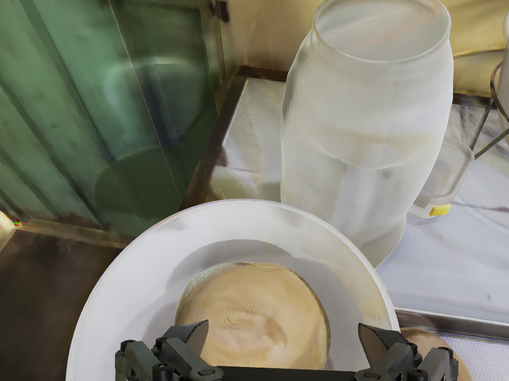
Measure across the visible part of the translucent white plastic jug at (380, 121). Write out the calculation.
Real size: about 14.2 cm
Opposite edges: (286, 80), (440, 148)
Size in pixels = sqrt((440 - 286)^2 + (148 - 80)^2) = 168 px
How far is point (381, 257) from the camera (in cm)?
45.0
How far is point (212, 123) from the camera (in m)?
0.934
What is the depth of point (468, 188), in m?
0.550
